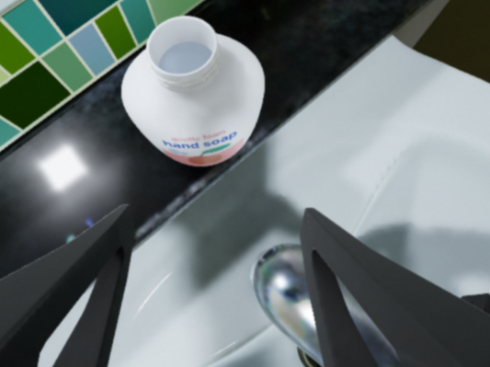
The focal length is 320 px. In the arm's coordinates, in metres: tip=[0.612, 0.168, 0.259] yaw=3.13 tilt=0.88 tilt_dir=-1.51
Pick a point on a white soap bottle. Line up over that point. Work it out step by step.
White soap bottle: at (223, 89)
Where the gripper would land: (231, 248)
Gap right in the picture ≈ 0.000 m
Gap up in the picture ≈ 0.070 m
Picture right, in the arm's axes = (cos(yaw), sin(yaw)) = (cos(3.13), sin(3.13)) = (-1.000, 0.012)
Picture up, in the arm's axes = (-sin(yaw), cos(yaw)) = (-0.012, -1.000)
Move = gap right × picture right + gap up × picture up = 0.000 × (-1.000, 0.012) + 0.070 × (-0.012, -1.000) = (-0.001, -0.070) m
Goal = tip + move = (0.612, 0.168) + (-0.001, -0.070) = (0.611, 0.098) m
Distance to move = √((-0.001)² + (-0.070)²) = 0.070 m
Lined up already (within 0.02 m)? 0.070 ≥ 0.02, so no
